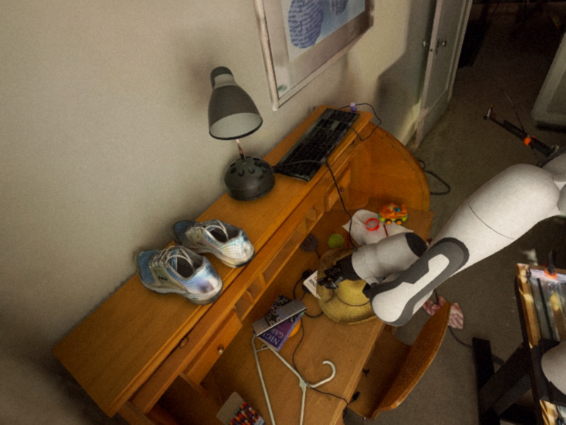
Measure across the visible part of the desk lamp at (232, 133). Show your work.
Actual size ≈ 10.4 cm
Endpoints: (214, 137), (258, 128)
Size in pixels = √((258 − 214)² + (137 − 128)²) = 45 px
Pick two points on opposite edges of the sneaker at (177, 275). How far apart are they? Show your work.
Actual size ≈ 11.9 cm
Endpoints: (173, 293), (185, 247)
Size in pixels = √((185 − 173)² + (293 − 247)²) = 48 px
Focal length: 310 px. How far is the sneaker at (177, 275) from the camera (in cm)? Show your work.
Depth = focal length × actual size ÷ size in pixels = 310 × 11.9 ÷ 48 = 76.9 cm
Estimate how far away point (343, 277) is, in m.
0.863
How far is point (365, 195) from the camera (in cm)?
149.8
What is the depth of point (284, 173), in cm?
103.7
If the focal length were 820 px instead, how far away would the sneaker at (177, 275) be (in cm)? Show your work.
Depth = focal length × actual size ÷ size in pixels = 820 × 11.9 ÷ 48 = 203.3 cm
